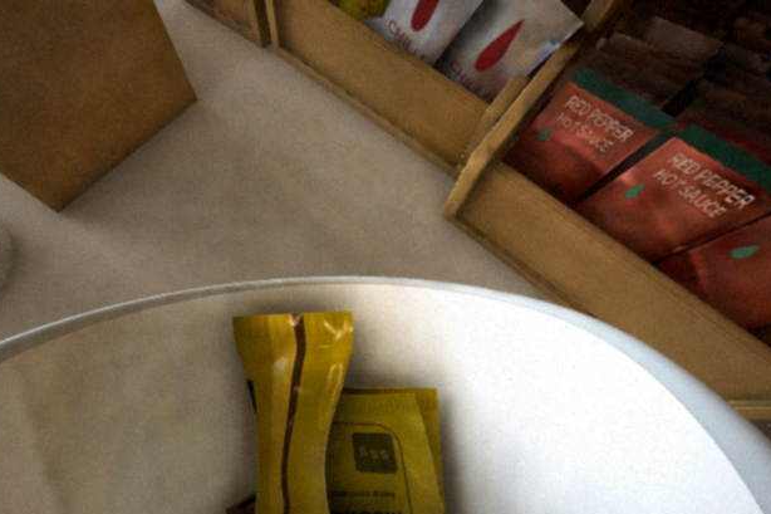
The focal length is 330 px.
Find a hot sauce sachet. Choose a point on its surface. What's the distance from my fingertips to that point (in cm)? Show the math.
Where the fingertips would meet: at (342, 508), depth ≈ 7.7 cm
Hot sauce sachet: at (560, 150), depth ≈ 14.3 cm
Ahead = object depth − fingertip depth = 14.3 − 7.7 = 6.6 cm
Right of the fingertips ≈ 9.1 cm
Down from the fingertips ≈ -10.9 cm
Distance = √(ahead² + right² + down²) = √(6.6² + 9.1² + (-10.9)²) = 15.7 cm
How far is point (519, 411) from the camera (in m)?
0.06
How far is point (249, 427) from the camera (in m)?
0.08
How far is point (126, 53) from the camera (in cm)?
16.1
